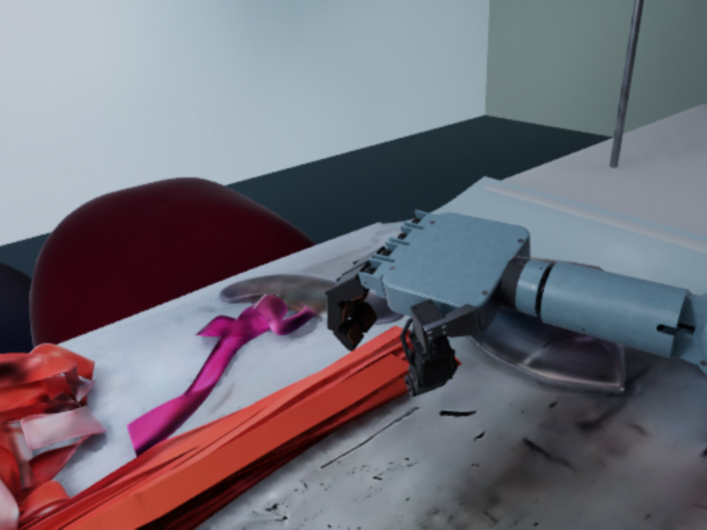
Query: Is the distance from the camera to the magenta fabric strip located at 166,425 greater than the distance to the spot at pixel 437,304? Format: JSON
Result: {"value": true}
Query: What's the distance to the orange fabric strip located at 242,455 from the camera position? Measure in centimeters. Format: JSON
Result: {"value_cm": 50.8}
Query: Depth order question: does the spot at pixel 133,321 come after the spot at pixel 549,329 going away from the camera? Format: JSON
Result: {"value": true}
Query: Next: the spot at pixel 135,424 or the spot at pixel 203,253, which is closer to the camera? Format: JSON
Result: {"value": "spot at pixel 135,424"}
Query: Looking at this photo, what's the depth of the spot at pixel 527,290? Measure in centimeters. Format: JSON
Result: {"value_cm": 40.3}
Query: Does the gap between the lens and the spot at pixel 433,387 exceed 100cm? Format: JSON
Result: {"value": false}
